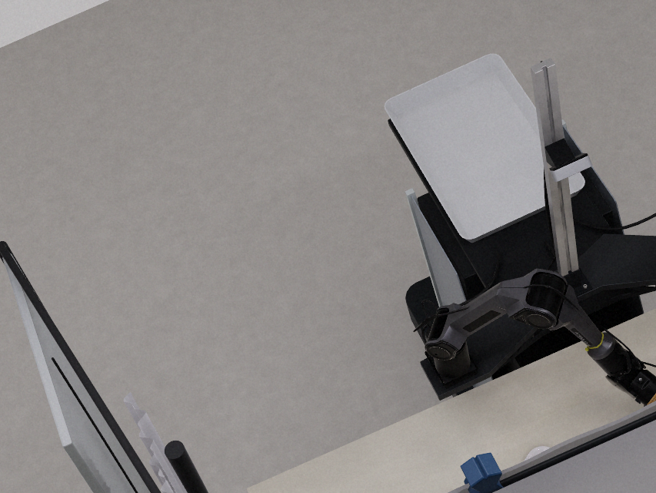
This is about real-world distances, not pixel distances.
| Distance (the point at (609, 260), the point at (631, 354)) | 0.36 m. |
| estimated depth of the point at (631, 354) | 2.90 m. |
| the point at (609, 260) observed depth | 3.22 m. |
| Euclidean distance the point at (402, 434) to the point at (441, 469) | 0.12 m. |
| the point at (614, 276) depth (from camera) | 3.19 m. |
